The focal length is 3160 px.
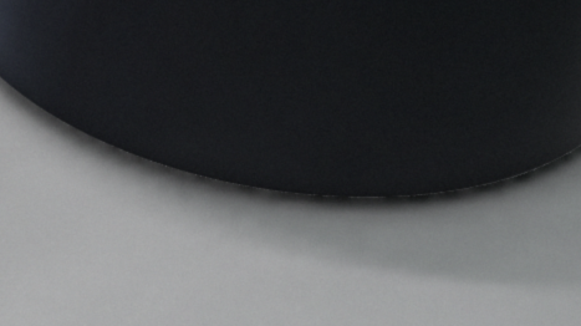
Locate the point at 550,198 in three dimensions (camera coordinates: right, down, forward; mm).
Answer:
(31, 4, 371)

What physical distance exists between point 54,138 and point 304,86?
3.2cm

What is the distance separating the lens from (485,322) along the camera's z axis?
0.349m

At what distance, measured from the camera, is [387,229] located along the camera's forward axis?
0.361 metres

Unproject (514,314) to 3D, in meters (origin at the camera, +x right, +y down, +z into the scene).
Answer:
(0.025, 0.017, 0.351)

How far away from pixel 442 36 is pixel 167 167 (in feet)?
0.118

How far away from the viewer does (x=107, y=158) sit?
365 mm

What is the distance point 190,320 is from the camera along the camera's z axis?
1.121 feet

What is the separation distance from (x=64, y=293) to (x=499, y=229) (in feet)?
0.175

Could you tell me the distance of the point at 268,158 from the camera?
35.9cm

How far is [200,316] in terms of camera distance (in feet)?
1.123

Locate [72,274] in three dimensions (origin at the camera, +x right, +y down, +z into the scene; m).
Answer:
(-0.024, 0.012, 0.346)

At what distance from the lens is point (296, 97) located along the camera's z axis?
356 mm

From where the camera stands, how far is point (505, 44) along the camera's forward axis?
1.182 ft

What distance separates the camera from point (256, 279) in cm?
34.9
